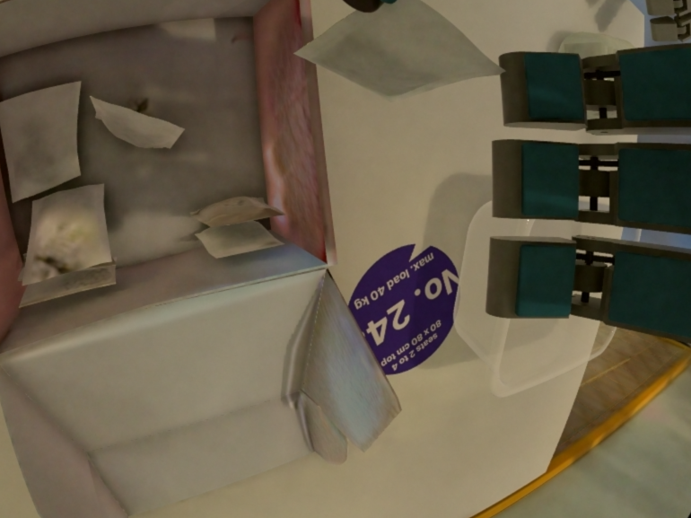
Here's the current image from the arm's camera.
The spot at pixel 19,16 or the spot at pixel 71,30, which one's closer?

The spot at pixel 19,16

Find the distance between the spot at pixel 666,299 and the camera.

Approx. 0.092 m

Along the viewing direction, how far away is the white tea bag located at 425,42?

Approx. 0.111 m

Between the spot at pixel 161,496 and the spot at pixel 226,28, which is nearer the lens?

The spot at pixel 226,28

